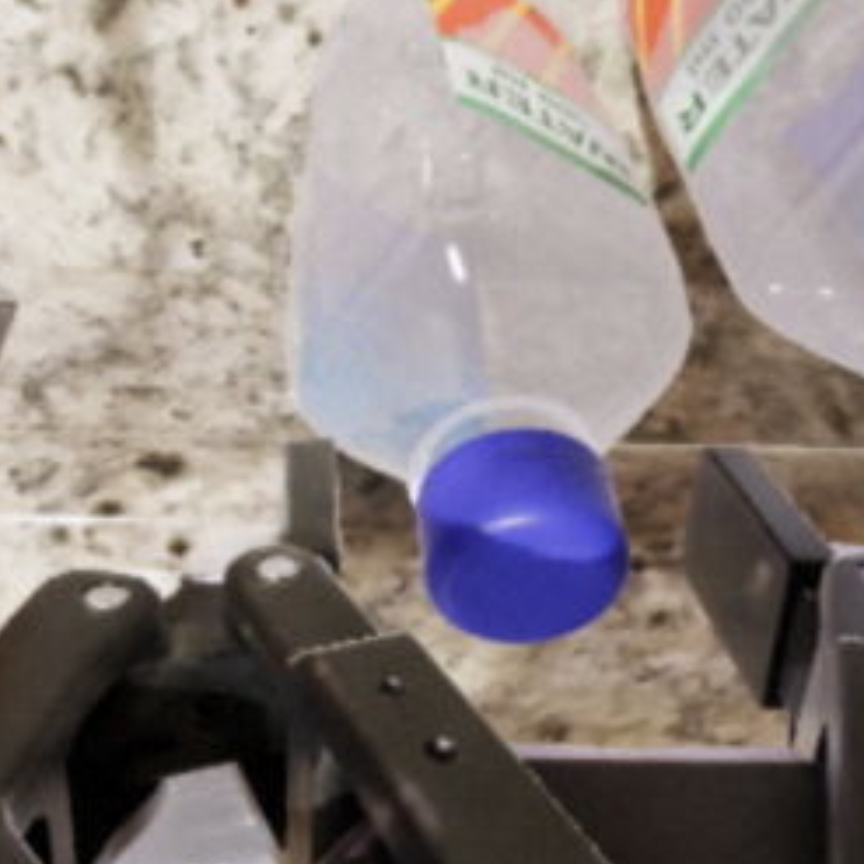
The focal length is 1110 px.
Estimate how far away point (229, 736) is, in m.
0.123
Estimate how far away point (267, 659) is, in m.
0.109
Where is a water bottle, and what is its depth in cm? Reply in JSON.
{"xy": [494, 302], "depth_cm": 17.7}
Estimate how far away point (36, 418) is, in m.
0.284
